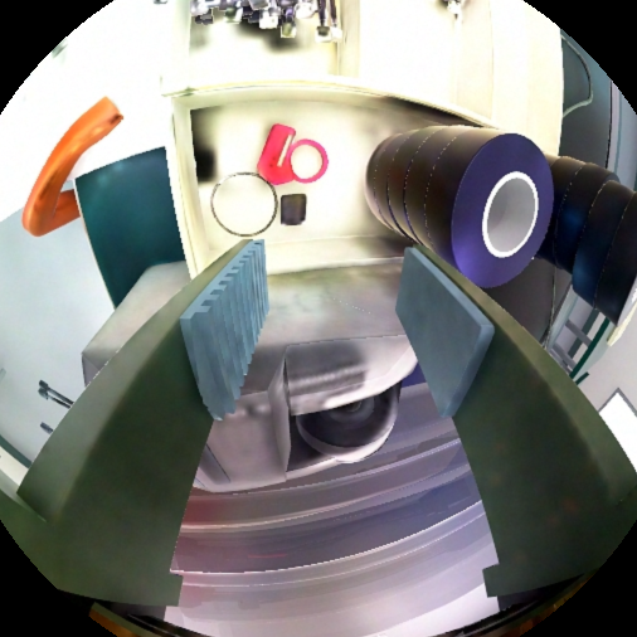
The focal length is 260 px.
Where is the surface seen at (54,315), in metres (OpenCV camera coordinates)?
(-1.376, -0.014, 0.856)

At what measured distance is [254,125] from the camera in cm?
12.7

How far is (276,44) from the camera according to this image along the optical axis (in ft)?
0.309

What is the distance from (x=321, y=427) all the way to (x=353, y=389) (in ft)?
0.200

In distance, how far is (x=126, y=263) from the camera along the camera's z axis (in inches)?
6.33

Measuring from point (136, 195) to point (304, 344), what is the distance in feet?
0.512

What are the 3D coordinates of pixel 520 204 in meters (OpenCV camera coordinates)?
(0.106, -0.060, 0.099)

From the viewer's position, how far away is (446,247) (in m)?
0.099

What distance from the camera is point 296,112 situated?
0.127 metres

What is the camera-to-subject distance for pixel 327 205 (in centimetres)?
17.0

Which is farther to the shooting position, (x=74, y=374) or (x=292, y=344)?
(x=74, y=374)

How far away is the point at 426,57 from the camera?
108 millimetres

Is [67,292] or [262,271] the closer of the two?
[262,271]

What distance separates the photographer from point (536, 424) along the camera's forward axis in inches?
0.92

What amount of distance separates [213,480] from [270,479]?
3.4 cm

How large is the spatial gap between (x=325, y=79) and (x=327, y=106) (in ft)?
0.147

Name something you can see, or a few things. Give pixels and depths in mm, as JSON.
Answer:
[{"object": "bent orange bar", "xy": [49, 205], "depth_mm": 91}]
